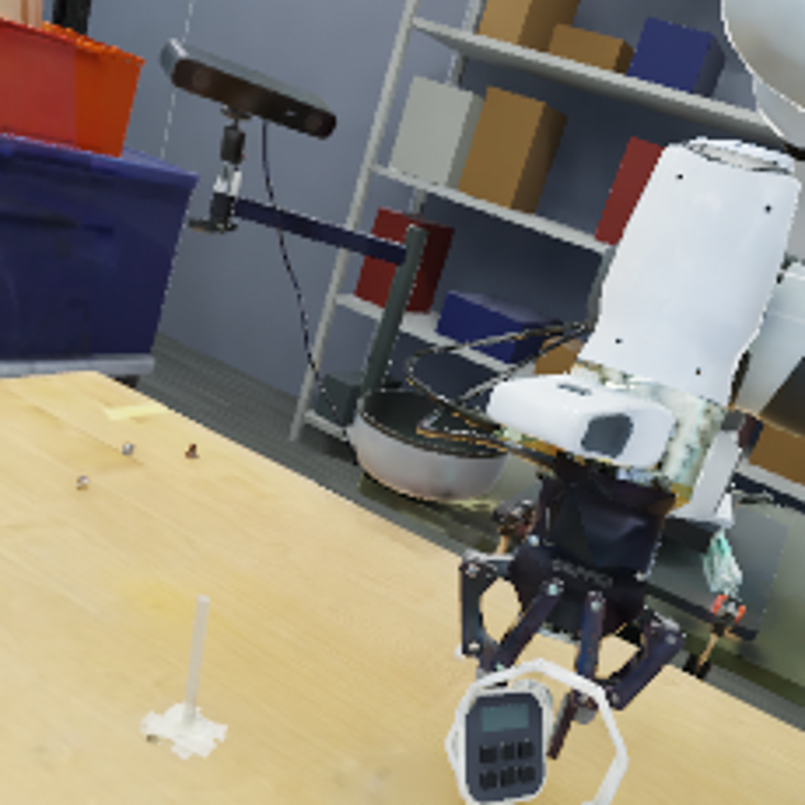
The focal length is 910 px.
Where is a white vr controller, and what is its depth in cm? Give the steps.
Pixel: (495, 761)
Edges: (458, 710), (615, 789)
Size in pixels = √((615 − 458)² + (789 − 710)²) = 176 px
Physical size ≈ 9.1 cm
Distance from the camera = focal length × physical size ÷ size in pixels = 910 × 9.1 ÷ 176 = 47.1 cm
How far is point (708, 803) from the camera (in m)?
0.668
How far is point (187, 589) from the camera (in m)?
0.717
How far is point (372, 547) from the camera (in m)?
0.894
